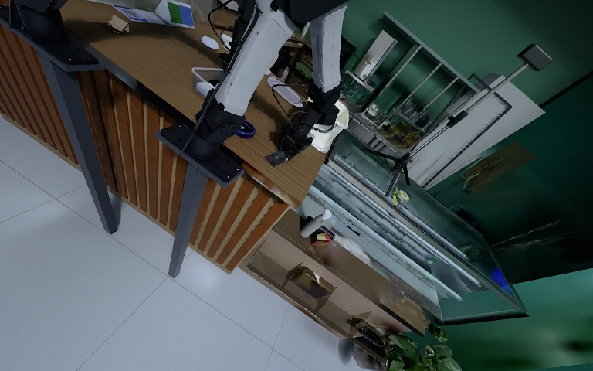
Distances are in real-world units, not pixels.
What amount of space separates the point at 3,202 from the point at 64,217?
25.2cm

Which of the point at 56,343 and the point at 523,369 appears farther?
the point at 523,369

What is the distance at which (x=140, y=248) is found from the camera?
115.2 centimetres

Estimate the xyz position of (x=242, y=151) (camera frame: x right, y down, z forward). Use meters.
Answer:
(-0.169, -0.106, 0.584)

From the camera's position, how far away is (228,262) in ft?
3.979

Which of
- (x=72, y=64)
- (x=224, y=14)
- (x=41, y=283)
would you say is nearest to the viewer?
(x=72, y=64)

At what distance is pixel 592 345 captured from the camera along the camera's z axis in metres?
0.795

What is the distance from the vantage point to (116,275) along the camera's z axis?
40.45 inches

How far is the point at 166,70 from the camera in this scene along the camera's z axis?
0.640m

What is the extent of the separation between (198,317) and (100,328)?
0.423m

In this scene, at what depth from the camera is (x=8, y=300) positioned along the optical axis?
2.674 feet

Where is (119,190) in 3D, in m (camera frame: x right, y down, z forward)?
(-1.119, 0.032, 1.169)

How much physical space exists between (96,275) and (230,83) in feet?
4.344

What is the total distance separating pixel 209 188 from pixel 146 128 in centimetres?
35.1

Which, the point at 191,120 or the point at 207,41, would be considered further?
the point at 207,41

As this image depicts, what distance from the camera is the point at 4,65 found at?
86.5 cm

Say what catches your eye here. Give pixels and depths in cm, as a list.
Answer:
- qr code card [140, 15]: 77.6 cm
- small beige holder [114, 23]: 62.9 cm
- black tripod stand [535, 59]: 60.3 cm
- black rectangular slab [274, 159]: 63.3 cm
- white wedge [170, 14]: 83.8 cm
- bottle [311, 229]: 89.3 cm

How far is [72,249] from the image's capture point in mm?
1006
